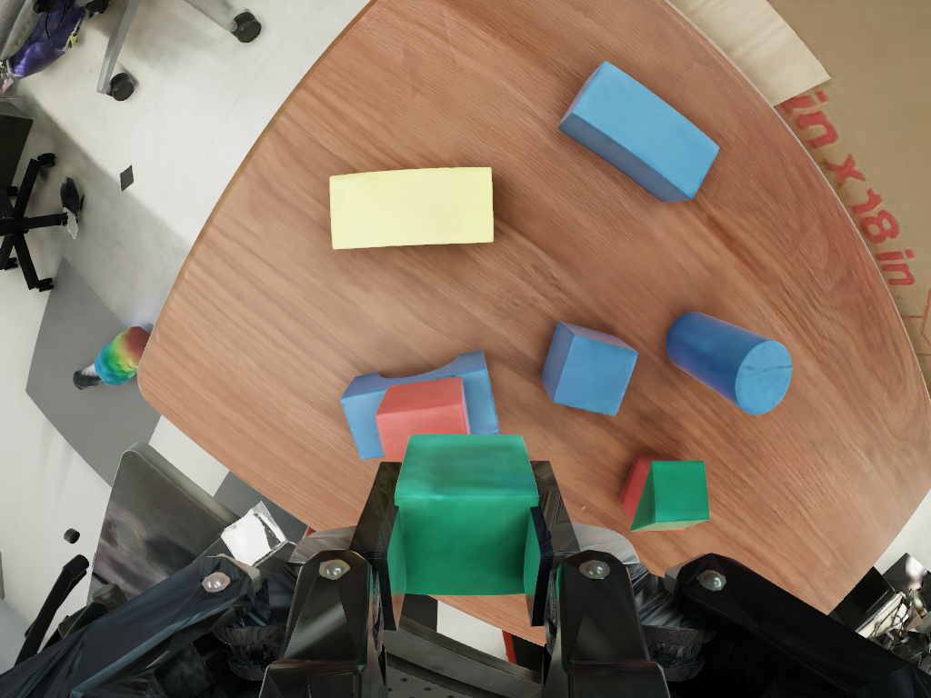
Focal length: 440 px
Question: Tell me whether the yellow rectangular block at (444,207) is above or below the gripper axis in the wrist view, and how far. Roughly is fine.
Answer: 7 centimeters up.

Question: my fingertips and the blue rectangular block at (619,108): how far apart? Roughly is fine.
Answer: Approximately 15 centimeters.

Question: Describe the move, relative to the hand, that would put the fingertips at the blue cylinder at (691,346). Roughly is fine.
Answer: 10 centimeters right, 2 centimeters up, 7 centimeters forward.

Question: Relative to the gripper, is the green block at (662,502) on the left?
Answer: Nope.

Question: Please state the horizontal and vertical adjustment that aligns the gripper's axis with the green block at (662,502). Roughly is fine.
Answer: 9 centimeters right, 4 centimeters down.

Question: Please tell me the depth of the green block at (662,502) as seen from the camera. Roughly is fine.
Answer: Approximately 17 centimeters.

